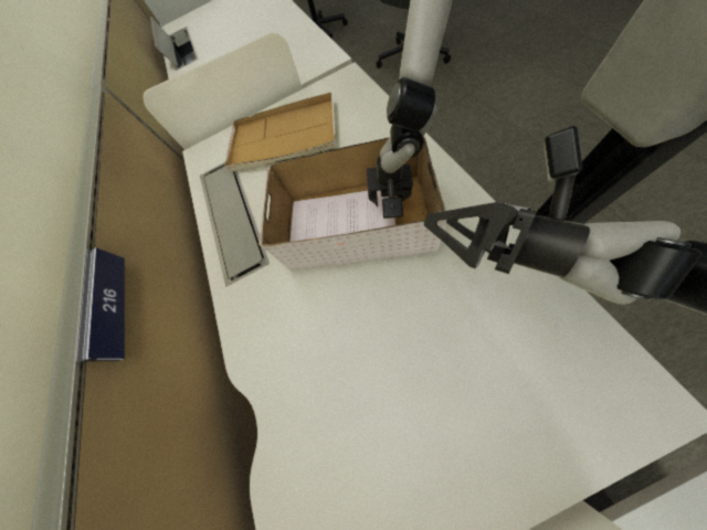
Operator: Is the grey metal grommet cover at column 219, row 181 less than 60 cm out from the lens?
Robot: No.
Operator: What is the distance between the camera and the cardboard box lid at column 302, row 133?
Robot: 82.2 cm.
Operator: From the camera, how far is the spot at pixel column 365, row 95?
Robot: 84.8 cm.
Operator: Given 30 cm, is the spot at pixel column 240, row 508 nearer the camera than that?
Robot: No.
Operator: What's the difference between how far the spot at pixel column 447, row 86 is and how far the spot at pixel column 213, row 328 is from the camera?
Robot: 121.1 cm.
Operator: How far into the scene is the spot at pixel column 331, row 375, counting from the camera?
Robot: 50.3 cm.
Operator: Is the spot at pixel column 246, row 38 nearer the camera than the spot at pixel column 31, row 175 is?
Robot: No.
